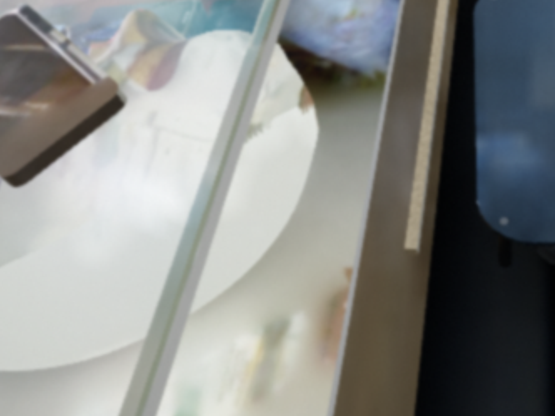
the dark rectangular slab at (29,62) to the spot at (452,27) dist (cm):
111
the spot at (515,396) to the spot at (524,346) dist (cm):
8
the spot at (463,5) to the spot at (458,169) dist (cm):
47
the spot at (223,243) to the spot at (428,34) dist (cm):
72
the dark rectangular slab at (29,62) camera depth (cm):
44
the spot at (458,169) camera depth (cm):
121
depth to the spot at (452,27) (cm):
136
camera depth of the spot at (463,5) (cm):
144
